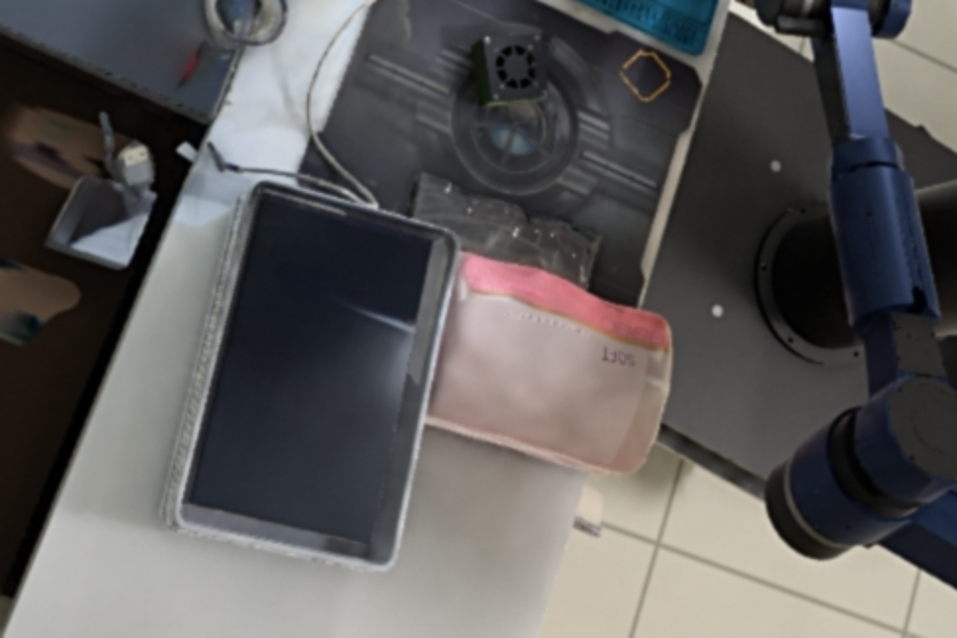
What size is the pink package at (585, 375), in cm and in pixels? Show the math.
Real size ~ 19.6 cm
Edges: (441, 336), (665, 398)
Apparent size = sqrt((665 - 441)**2 + (398 - 336)**2) = 232 px
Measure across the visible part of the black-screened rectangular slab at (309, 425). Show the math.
Real size ~ 27.4 cm
Edges: (279, 550), (363, 205)
Apparent size = sqrt((363 - 279)**2 + (550 - 205)**2) = 355 px
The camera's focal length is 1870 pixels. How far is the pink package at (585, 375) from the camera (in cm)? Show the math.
Distance = focal length * real size / apparent size = 1870 * 19.6 / 232 = 158.0 cm
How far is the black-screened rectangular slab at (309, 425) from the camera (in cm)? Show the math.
Distance = focal length * real size / apparent size = 1870 * 27.4 / 355 = 144.3 cm
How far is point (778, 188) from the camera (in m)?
2.23
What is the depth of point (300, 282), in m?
1.45
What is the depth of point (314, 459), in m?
1.43
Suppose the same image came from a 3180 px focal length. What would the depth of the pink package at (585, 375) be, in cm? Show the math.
Distance = focal length * real size / apparent size = 3180 * 19.6 / 232 = 268.7 cm
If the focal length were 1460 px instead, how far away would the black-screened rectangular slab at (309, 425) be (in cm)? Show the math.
Distance = focal length * real size / apparent size = 1460 * 27.4 / 355 = 112.7 cm
